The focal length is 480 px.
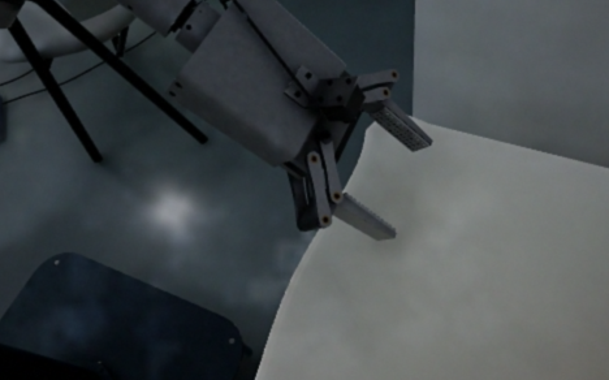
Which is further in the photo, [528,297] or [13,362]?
[13,362]

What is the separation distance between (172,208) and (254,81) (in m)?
1.156

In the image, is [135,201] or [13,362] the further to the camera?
[135,201]

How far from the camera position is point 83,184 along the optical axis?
1.520m

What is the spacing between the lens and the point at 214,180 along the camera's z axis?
1.445 m

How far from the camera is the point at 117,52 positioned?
1166 mm

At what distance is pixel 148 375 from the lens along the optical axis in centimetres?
95.6

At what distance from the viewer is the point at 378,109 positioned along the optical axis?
0.400 m

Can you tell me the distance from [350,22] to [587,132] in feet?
2.842

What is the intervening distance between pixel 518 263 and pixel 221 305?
0.945 metres

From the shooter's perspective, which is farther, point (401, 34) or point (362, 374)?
point (401, 34)

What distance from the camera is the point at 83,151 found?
158.3 cm

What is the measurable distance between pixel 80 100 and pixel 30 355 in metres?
1.122

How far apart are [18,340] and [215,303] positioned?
0.424m

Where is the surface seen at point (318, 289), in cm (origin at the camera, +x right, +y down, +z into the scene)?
(1.3, 9.2, 45.3)

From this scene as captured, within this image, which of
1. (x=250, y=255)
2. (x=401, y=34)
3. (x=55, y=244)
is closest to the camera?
(x=250, y=255)

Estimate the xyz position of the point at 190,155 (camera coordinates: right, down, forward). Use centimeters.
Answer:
(-34.8, -10.7, 150.3)

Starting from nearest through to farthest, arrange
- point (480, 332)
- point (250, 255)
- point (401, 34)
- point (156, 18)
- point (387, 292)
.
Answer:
point (156, 18) < point (480, 332) < point (387, 292) < point (250, 255) < point (401, 34)

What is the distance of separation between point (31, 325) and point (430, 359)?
0.940 metres

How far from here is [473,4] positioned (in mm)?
962

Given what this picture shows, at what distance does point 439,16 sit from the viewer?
1.023 meters

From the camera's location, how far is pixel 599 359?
0.384m

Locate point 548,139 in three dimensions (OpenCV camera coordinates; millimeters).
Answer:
(627, -129, 1212)
